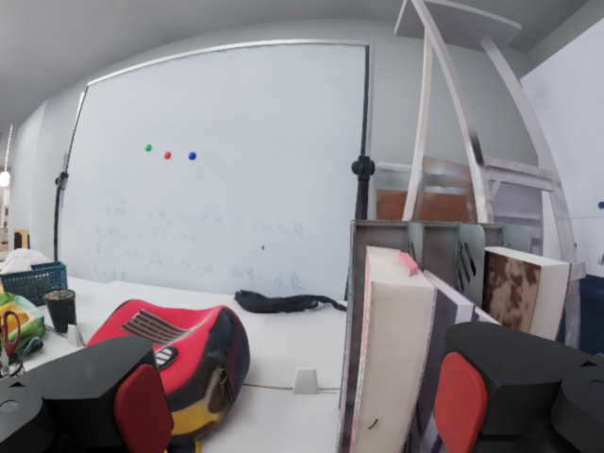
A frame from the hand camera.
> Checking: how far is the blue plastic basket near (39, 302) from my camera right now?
54.3 centimeters
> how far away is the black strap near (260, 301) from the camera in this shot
82.8 centimeters
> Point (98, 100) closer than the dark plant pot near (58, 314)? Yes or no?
no
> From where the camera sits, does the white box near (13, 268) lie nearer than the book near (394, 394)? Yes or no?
no
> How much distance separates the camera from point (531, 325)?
15.3 centimeters
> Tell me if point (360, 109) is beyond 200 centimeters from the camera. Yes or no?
no
